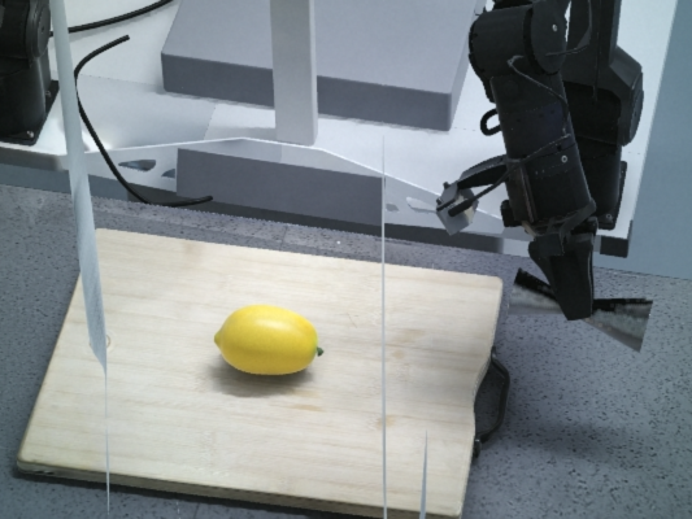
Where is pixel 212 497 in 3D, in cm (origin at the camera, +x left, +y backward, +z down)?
(11.2, -216.0, 19.9)

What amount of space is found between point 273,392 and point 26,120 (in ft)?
1.73

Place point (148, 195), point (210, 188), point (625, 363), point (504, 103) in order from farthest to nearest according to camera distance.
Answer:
point (148, 195) → point (210, 188) → point (625, 363) → point (504, 103)

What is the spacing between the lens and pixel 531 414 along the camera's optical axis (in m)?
2.22

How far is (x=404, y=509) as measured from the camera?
2125 mm

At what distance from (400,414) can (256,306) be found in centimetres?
15.3

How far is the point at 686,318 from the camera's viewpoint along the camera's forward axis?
229.3 cm

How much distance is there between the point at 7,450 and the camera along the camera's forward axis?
7.210ft

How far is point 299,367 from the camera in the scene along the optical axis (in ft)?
7.24

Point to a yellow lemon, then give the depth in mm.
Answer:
(264, 328), 2182 mm

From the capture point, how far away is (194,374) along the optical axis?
7.316ft

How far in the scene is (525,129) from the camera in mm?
2069

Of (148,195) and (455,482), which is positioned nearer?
(455,482)

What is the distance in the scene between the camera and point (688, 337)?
2.28 meters

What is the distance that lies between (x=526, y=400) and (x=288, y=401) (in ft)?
0.67

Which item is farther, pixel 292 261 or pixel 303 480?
pixel 292 261

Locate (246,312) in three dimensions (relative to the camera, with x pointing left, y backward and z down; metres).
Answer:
(0.085, -2.194, 0.045)

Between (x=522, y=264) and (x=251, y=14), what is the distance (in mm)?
473
